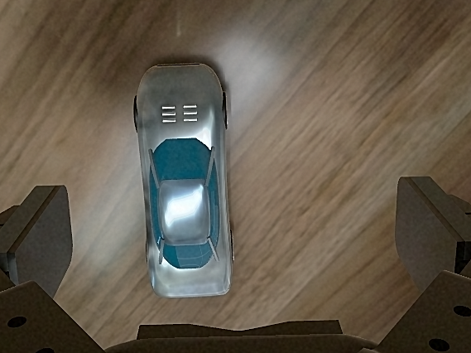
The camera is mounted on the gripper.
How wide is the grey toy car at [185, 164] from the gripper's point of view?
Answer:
0.03 m
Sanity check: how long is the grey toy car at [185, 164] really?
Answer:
0.09 m
